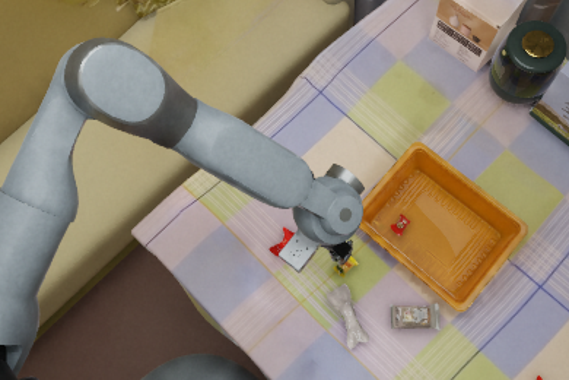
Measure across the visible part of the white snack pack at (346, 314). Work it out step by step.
Physical size ≈ 10.5 cm
Endpoints: (335, 288), (359, 341)
Apparent size = √((359 - 335)² + (341 - 288)²) = 58 px
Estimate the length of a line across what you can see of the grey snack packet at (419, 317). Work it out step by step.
Physical size ≈ 8.5 cm
Endpoints: (391, 317), (438, 317)
Apparent size = 438 - 391 = 47 px
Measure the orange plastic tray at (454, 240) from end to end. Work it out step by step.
Physical size ≈ 26.3 cm
Endpoints: (380, 178), (497, 271)
Apparent size = √((497 - 380)² + (271 - 178)²) = 149 px
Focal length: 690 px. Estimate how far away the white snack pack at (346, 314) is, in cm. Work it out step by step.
Depth = focal length × physical size / apparent size = 690 × 10.5 / 58 = 124.9 cm
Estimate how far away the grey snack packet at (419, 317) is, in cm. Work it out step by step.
Depth = focal length × physical size / apparent size = 690 × 8.5 / 47 = 124.8 cm
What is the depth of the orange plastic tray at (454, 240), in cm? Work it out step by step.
Depth = focal length × physical size / apparent size = 690 × 26.3 / 149 = 121.8 cm
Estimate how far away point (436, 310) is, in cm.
124.4
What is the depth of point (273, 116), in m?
1.411
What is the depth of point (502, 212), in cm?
124.7
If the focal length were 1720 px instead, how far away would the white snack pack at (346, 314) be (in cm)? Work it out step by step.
Depth = focal length × physical size / apparent size = 1720 × 10.5 / 58 = 311.4 cm
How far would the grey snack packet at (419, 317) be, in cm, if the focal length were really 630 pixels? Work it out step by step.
Depth = focal length × physical size / apparent size = 630 × 8.5 / 47 = 113.9 cm
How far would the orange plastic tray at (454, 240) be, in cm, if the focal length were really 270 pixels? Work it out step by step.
Depth = focal length × physical size / apparent size = 270 × 26.3 / 149 = 47.7 cm
